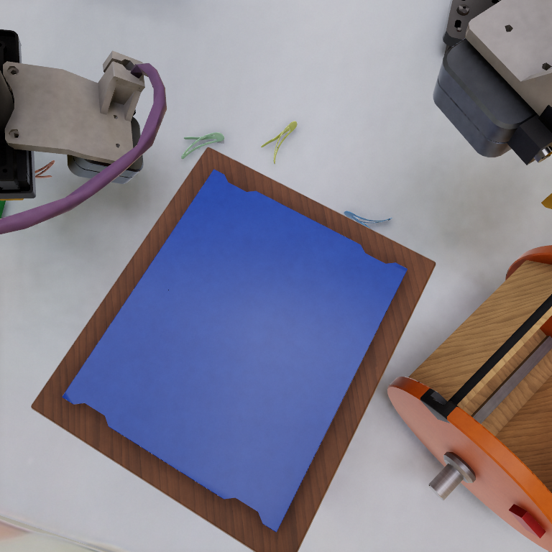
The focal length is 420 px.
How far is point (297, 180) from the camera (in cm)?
39.7
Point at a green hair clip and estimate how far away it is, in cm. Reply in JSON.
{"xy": [219, 138], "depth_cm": 40.0}
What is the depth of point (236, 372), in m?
0.190
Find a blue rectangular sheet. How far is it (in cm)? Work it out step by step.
Position in the image: (278, 321)
Edge pixels: (168, 464), (320, 224)
Size in the image = sqrt((320 - 168)^2 + (464 - 224)^2) = 284 px
Real size ≈ 13.0 cm
Depth = focal length * real size / size in the image = 420 * 13.0 / 284 = 19.2 cm
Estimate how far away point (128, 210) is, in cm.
38.9
